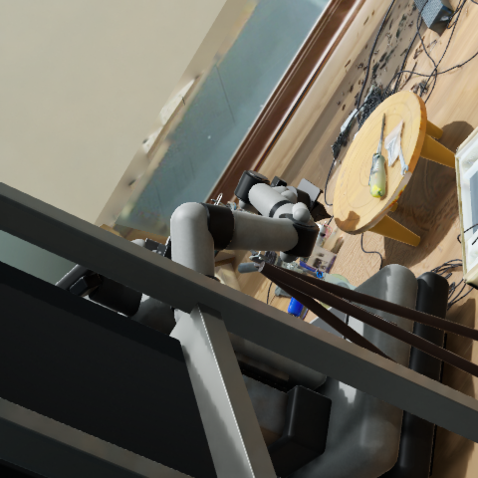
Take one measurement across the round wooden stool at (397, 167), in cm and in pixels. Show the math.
Physical span: about 29.3 cm
Endpoints: (366, 230), (426, 110)
Span in the image = sqrt((426 - 366)^2 + (230 - 110)^2) = 134 px
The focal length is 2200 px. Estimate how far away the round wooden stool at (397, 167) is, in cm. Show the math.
Depth = focal length * physical span / span in the image = 2200 * 29.3 / 134 = 481.0 cm
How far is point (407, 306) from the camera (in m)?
4.450
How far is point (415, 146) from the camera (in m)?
4.751
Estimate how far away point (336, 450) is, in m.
4.332
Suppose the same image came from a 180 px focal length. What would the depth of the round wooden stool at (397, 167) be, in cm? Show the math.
Depth = focal length * physical span / span in the image = 180 * 29.3 / 134 = 39.4 cm
